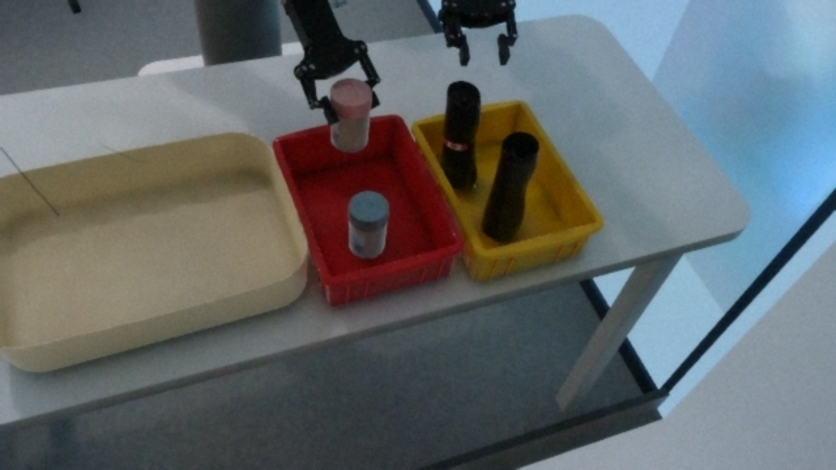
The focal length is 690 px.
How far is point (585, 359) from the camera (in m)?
1.423
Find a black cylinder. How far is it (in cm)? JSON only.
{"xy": [510, 196], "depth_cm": 85.4}
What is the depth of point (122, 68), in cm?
214.7
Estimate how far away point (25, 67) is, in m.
2.109
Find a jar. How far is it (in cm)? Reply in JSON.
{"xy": [350, 133], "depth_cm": 83.2}
